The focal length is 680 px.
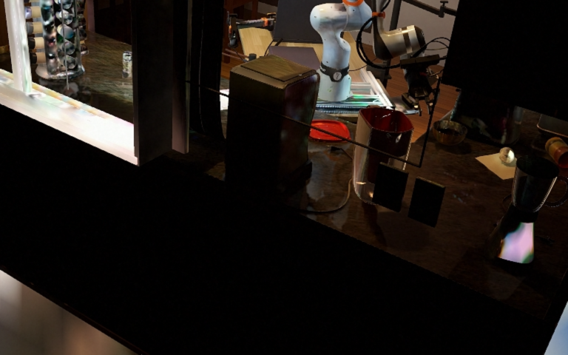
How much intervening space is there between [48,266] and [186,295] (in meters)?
0.770

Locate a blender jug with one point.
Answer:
(527, 180)

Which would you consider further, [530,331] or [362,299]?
[362,299]

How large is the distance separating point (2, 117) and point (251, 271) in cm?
117.5

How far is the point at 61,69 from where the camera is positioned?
2588 millimetres

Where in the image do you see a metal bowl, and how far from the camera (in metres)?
(456, 135), 2.442 metres

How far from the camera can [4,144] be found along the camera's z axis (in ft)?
8.652

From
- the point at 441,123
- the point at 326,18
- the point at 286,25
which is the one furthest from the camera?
the point at 286,25

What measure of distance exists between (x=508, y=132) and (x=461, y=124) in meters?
0.164

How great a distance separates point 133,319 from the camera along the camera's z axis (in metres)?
2.621

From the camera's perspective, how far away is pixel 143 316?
257.4cm

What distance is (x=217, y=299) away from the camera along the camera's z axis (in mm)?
2291

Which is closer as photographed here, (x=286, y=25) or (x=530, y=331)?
(x=530, y=331)

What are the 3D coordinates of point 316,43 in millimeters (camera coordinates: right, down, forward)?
(170, -693, 3509)

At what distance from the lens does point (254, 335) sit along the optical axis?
2259 mm

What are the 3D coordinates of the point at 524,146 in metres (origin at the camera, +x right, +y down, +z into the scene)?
(0.868, -0.113, 2.453)

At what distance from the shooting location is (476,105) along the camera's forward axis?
7.926ft

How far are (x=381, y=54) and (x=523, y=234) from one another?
92.0 centimetres

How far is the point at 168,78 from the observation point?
6.488 feet
